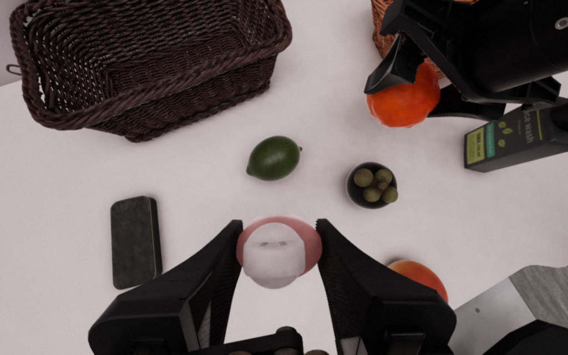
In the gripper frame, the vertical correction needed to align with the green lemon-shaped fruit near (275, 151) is 2 cm up.
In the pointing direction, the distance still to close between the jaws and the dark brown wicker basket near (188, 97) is 17 cm.
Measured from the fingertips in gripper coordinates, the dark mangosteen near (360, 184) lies 10 cm to the right, 2 cm down and 11 cm forward.
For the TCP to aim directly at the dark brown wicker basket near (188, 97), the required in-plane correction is 12 cm to the left and 8 cm up.
